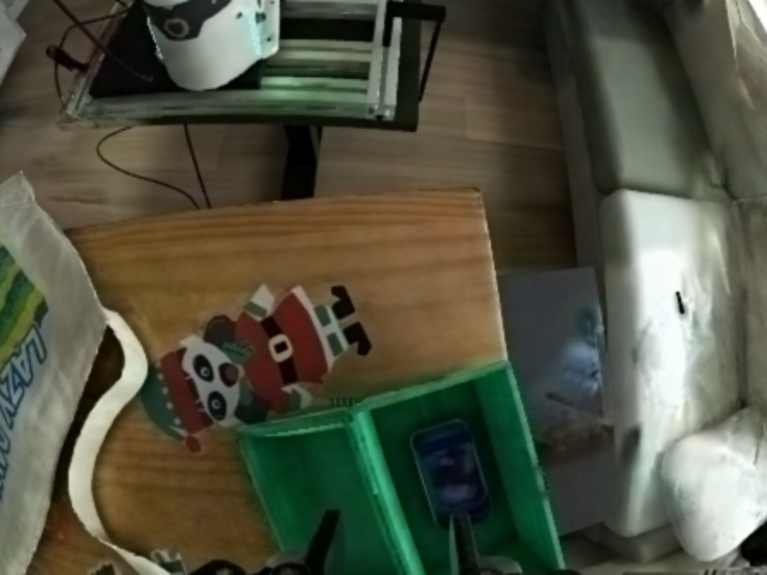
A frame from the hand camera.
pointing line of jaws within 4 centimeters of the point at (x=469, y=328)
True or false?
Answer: False.
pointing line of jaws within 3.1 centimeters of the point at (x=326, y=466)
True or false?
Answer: False.
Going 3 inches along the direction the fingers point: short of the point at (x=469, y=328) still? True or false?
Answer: True.
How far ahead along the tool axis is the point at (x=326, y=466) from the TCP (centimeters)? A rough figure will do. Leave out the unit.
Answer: 9
